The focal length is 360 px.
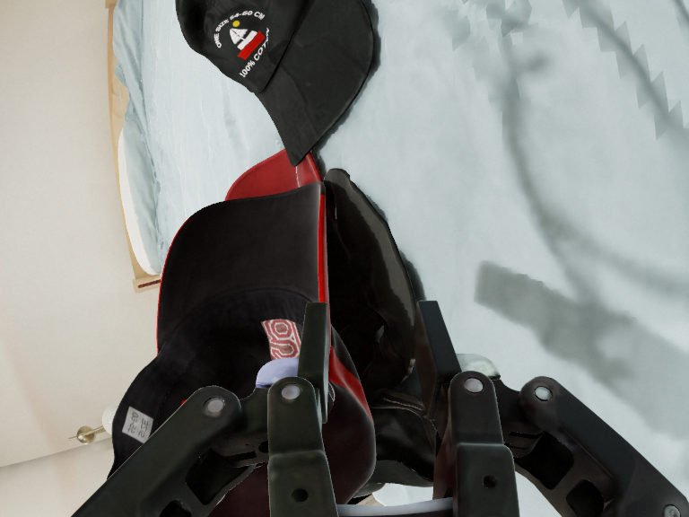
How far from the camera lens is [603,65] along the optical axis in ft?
0.267

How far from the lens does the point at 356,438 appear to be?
0.170 m

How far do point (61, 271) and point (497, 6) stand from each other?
2.025 metres

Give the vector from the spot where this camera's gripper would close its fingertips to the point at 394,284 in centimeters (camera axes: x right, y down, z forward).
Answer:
(1.9, -0.9, 7.6)

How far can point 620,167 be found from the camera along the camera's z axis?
0.091 metres

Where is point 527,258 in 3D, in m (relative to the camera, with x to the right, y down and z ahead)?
(0.076, 0.000, 0.135)

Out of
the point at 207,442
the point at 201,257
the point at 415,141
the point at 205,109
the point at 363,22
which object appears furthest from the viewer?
the point at 205,109

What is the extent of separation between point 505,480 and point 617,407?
10.5 cm

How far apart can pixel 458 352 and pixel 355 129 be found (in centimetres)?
14.8

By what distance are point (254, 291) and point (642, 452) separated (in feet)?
0.840

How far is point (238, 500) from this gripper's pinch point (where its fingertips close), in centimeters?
13.2

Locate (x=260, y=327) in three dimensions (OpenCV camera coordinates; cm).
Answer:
(-6.4, 5.2, 26.2)

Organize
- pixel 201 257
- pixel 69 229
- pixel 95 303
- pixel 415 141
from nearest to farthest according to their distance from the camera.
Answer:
pixel 415 141, pixel 201 257, pixel 69 229, pixel 95 303

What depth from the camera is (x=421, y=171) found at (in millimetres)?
172

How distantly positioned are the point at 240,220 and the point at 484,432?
9.64 inches

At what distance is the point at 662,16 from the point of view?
0.063m

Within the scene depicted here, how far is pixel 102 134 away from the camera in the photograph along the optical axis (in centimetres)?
148.2

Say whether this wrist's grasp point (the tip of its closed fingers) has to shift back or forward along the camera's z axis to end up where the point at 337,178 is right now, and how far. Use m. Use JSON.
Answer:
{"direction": "forward", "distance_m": 0.107}

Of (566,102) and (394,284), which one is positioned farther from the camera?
(394,284)

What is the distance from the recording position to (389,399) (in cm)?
22.2

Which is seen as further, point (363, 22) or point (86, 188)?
point (86, 188)

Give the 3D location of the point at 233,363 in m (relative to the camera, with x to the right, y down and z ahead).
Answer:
(-0.090, 0.085, 0.270)

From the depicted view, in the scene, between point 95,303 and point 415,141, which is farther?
point 95,303

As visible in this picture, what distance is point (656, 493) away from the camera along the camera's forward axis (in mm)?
44

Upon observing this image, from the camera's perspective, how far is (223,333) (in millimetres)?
253

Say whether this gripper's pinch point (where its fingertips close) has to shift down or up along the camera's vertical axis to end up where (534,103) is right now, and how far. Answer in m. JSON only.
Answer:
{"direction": "up", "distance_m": 0.084}

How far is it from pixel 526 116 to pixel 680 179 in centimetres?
6.4
